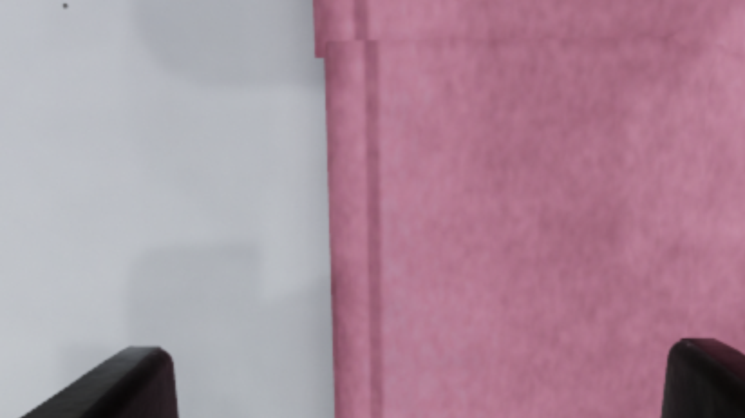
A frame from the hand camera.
Using the camera on my hand, how far up or down is pixel (x=366, y=266) from where I point (inches)?
=> 0.2 up
How far must I push the gripper forward so the fingertips line up with pixel (x=366, y=266) (inches)?
=> 1.4
how far sideways is pixel (x=366, y=266) from the tool tip
(Unit: inches)
=> 0.4 to the left
